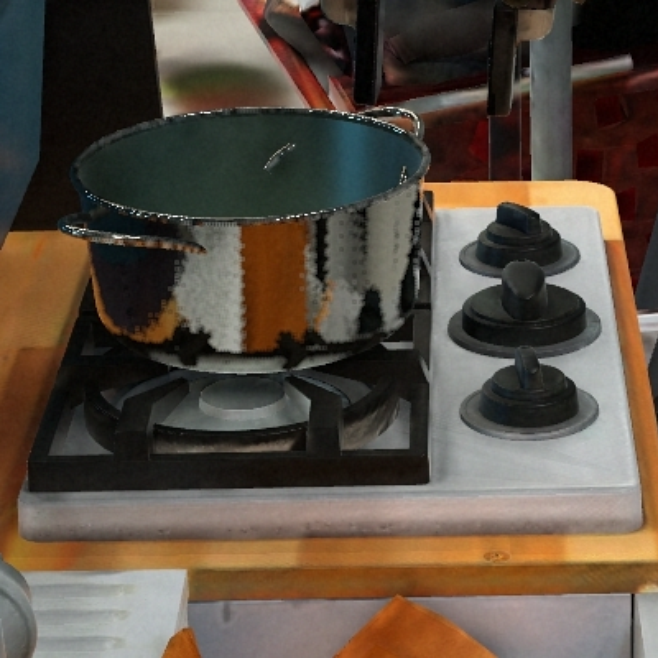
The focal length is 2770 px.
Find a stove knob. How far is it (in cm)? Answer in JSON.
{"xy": [527, 232], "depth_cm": 114.0}
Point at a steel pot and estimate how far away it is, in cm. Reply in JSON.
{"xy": [224, 250], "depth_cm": 95.5}
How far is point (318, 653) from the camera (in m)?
0.937
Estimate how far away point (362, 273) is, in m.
0.977
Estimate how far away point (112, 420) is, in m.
0.972
